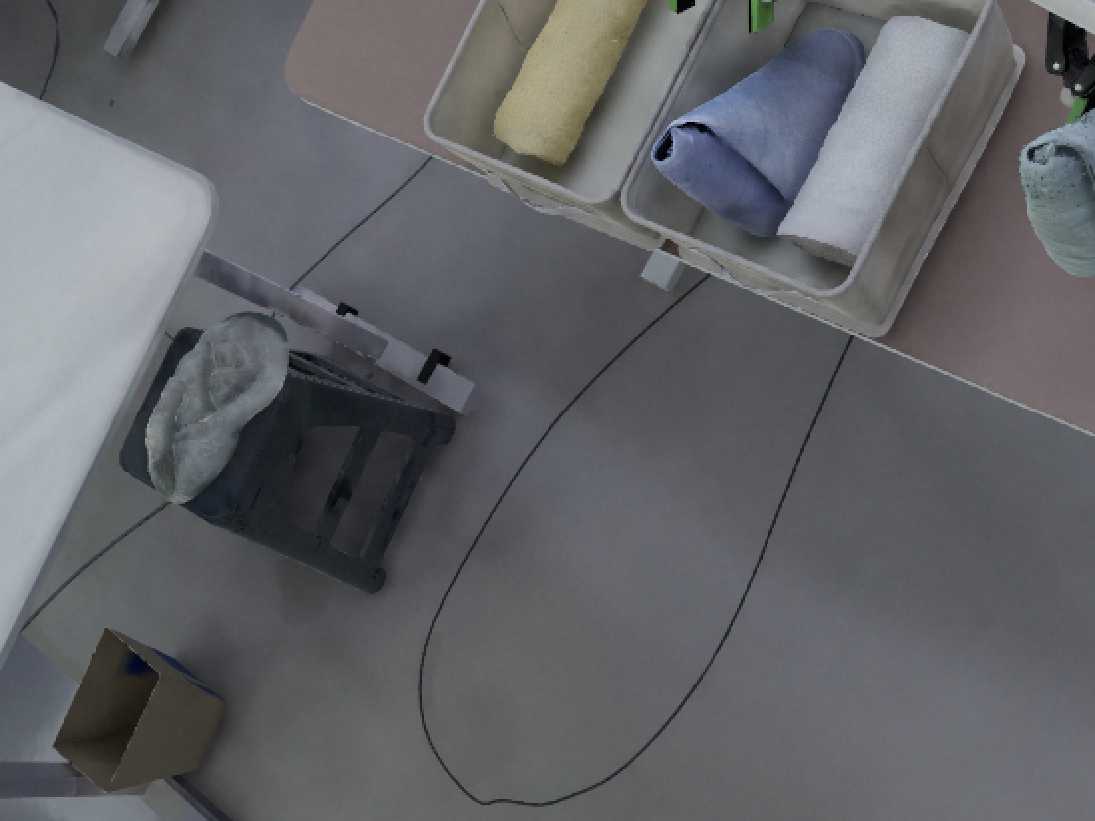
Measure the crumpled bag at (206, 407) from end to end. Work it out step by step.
Actual size ≈ 30.9 cm
Opposite edges: (153, 482), (272, 317)
Size in pixels = sqrt((272 - 153)^2 + (482 - 317)^2) = 203 px
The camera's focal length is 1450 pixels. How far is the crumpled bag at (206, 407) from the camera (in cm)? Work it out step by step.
Depth = focal length * actual size / size in pixels = 1450 * 30.9 / 203 = 220.7 cm
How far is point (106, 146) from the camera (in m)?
1.81
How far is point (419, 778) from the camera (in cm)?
233.6
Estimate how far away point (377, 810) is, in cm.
235.9
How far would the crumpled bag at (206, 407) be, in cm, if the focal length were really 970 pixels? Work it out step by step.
Depth = focal length * actual size / size in pixels = 970 * 30.9 / 203 = 147.7 cm
